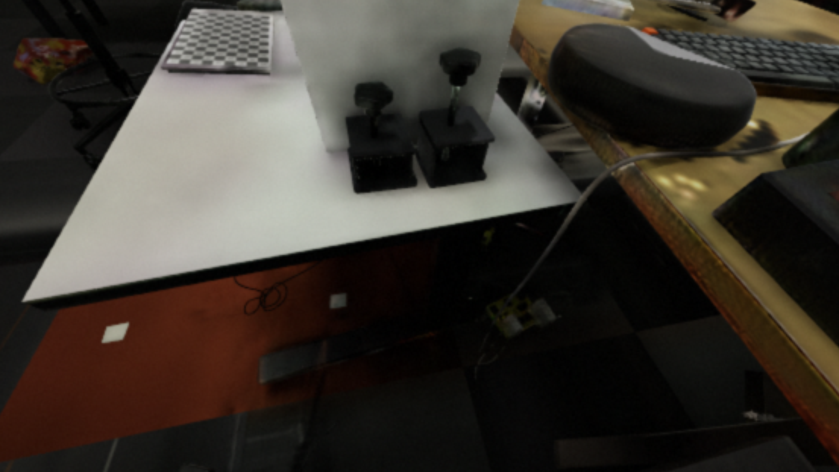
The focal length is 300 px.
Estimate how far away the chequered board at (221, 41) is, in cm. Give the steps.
Physical span ≈ 20.4 cm
Edges: (174, 40), (272, 44)
Span in the image = √((272 - 174)² + (44 - 40)²) = 98 px
Depth = focal length × physical span / span in the image = 300 × 20.4 / 98 = 62.4 cm
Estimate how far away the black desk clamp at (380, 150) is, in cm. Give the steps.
Physical span ≈ 13.1 cm
Edges: (372, 82), (385, 191)
Span in the image = √((385 - 372)² + (191 - 82)²) = 110 px
Depth = focal length × physical span / span in the image = 300 × 13.1 / 110 = 35.7 cm
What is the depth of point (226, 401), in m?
0.79
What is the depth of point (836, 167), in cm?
20.5
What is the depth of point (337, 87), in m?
0.37
